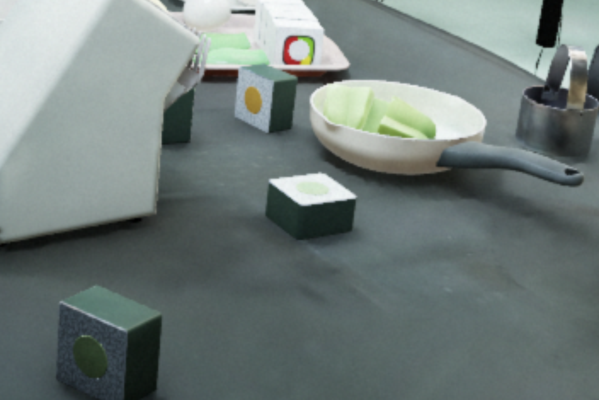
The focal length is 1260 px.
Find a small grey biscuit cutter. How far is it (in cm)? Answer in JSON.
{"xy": [555, 116], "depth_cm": 86.4}
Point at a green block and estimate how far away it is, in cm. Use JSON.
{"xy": [123, 358], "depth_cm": 49.8}
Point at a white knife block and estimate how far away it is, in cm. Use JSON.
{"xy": [96, 65], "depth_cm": 62.0}
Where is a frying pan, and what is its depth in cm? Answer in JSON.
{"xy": [462, 130], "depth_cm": 85.6}
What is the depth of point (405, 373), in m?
0.567
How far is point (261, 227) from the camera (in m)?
0.694
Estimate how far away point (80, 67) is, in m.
0.615
